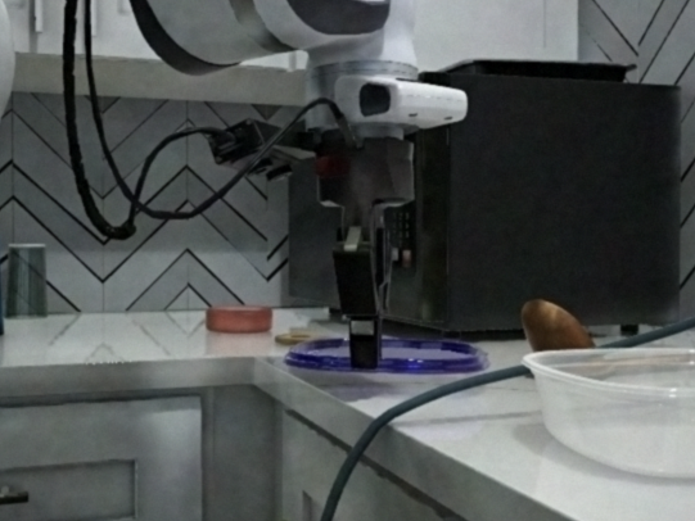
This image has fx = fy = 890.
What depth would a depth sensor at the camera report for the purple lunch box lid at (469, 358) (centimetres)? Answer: 70.1cm
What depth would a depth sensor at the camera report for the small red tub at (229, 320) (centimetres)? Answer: 116.5cm
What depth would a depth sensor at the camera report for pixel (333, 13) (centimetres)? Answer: 58.6cm
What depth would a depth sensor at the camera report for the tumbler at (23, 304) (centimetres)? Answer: 137.0cm
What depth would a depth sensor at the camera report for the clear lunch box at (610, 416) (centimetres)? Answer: 46.9cm
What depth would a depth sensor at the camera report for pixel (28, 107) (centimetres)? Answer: 145.4cm
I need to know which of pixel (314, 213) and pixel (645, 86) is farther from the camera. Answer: pixel (314, 213)
